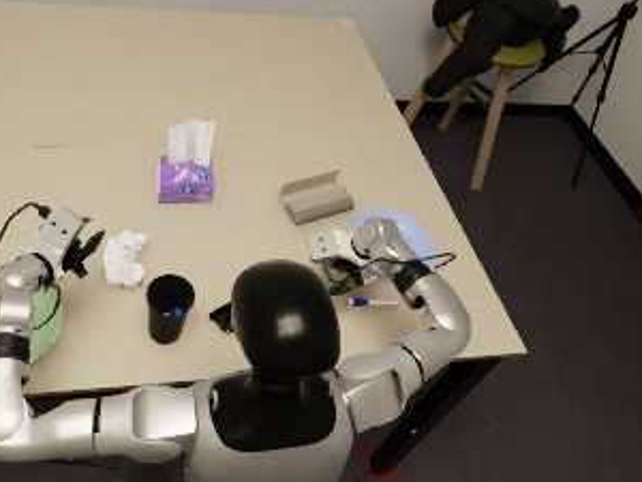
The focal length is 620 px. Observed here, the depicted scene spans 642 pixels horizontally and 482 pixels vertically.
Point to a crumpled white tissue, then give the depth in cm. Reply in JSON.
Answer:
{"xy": [120, 253], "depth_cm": 114.2}

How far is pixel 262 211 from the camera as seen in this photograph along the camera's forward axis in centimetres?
136.4

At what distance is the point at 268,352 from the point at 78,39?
1.270 metres

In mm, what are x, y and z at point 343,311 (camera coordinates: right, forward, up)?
(38, 1265, -134)

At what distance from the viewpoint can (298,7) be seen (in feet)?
7.737

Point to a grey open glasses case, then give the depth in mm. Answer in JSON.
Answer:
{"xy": [322, 208], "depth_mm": 1375}

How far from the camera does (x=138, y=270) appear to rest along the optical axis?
3.732 ft

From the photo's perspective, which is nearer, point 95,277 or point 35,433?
point 35,433

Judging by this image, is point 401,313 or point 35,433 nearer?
point 35,433

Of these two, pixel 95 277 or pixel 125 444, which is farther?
pixel 95 277

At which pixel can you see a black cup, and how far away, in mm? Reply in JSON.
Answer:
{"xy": [161, 294], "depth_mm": 1091}

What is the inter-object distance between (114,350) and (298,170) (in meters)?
0.612

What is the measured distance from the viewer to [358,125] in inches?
64.18

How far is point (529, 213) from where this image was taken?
2.793m

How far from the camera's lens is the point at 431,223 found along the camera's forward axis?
4.851ft

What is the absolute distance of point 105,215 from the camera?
1242 mm

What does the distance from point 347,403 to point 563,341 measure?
1785 millimetres

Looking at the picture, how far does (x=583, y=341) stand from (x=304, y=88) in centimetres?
145.5

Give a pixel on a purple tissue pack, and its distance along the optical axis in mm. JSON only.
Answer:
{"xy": [193, 159], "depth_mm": 1305}

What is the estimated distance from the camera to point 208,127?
1.275 meters

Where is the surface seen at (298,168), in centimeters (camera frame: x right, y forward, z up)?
(-5.8, 147.5, 17.7)
